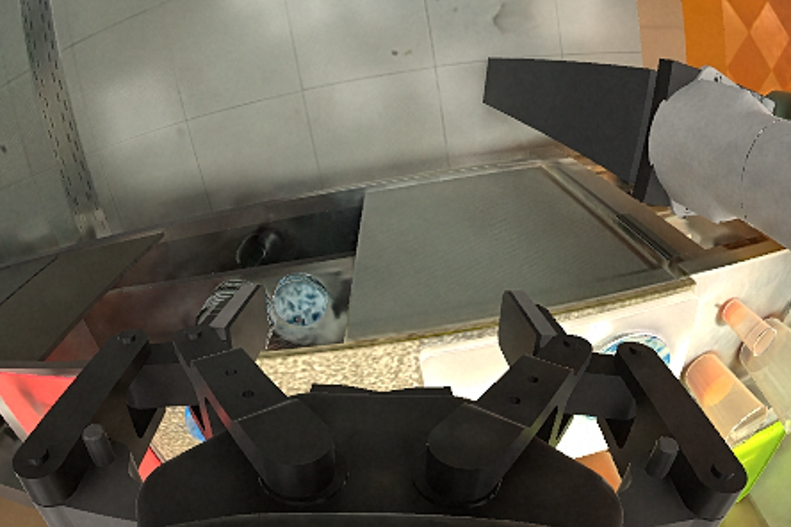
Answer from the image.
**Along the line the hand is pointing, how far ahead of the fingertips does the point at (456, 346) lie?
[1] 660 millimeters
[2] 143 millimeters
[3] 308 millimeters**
[3] 308 millimeters

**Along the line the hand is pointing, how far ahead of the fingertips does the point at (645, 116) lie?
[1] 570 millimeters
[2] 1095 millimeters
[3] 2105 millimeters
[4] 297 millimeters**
[4] 297 millimeters

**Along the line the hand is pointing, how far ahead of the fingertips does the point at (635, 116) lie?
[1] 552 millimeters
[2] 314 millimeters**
[2] 314 millimeters

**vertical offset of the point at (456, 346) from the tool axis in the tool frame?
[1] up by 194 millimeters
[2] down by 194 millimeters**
[2] down by 194 millimeters

